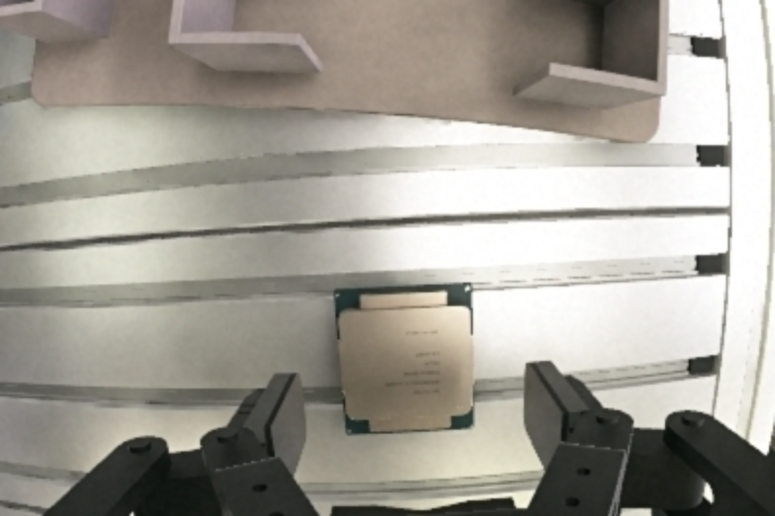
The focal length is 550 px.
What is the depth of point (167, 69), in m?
0.16
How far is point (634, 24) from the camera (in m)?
0.14
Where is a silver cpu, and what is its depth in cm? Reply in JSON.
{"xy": [397, 334], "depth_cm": 17.6}
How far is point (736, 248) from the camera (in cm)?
18.0
